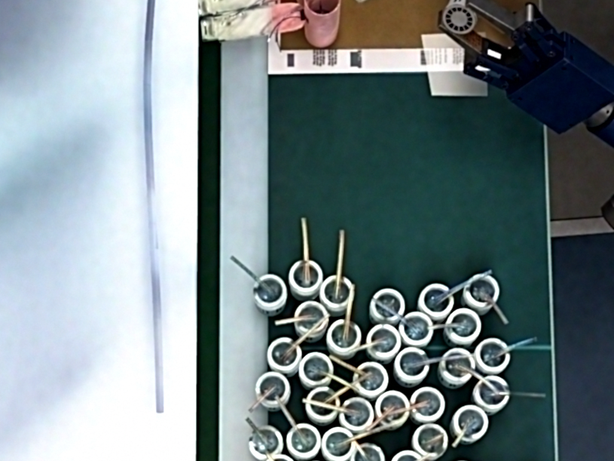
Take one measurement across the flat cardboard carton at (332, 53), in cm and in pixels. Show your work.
Real size ≈ 17.6 cm
Opposite edges: (268, 53), (424, 53)
Size in the image = 424 − 268 = 156 px
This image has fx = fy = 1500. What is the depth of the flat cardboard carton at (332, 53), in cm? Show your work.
Depth = focal length × real size ÷ size in the image = 1500 × 17.6 ÷ 156 = 169.2 cm
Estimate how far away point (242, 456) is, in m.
1.615
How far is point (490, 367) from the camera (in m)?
1.567
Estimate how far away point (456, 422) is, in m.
1.559
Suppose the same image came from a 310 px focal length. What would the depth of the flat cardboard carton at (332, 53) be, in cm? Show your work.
Depth = focal length × real size ÷ size in the image = 310 × 17.6 ÷ 156 = 35.0 cm
